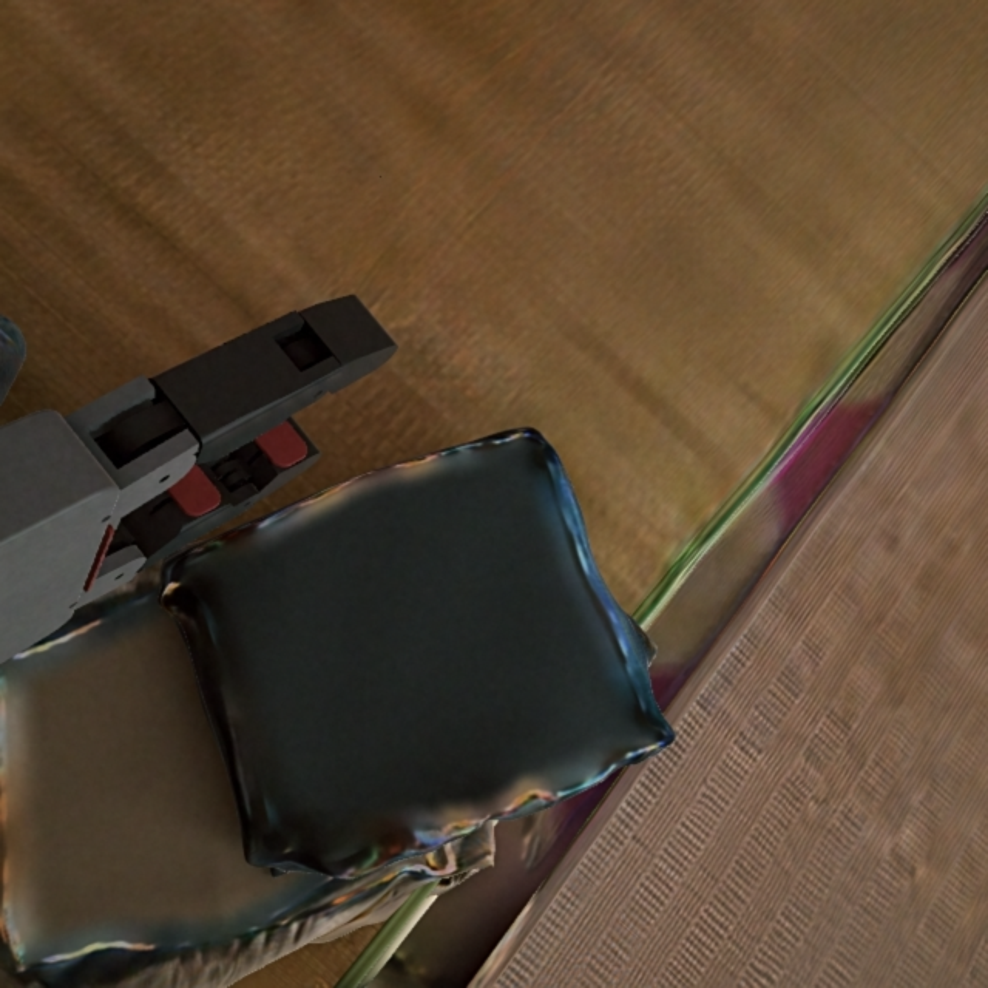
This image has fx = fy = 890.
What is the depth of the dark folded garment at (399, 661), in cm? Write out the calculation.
True span: about 28.9 cm
Edges: (211, 732), (606, 584)
Span in pixels = sqrt((606 - 211)^2 + (732 - 584)^2) = 422 px
Distance = focal length * true span / span in pixels = 890 * 28.9 / 422 = 61.0 cm
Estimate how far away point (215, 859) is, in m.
0.58
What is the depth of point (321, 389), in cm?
46.9
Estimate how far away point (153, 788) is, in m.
0.58
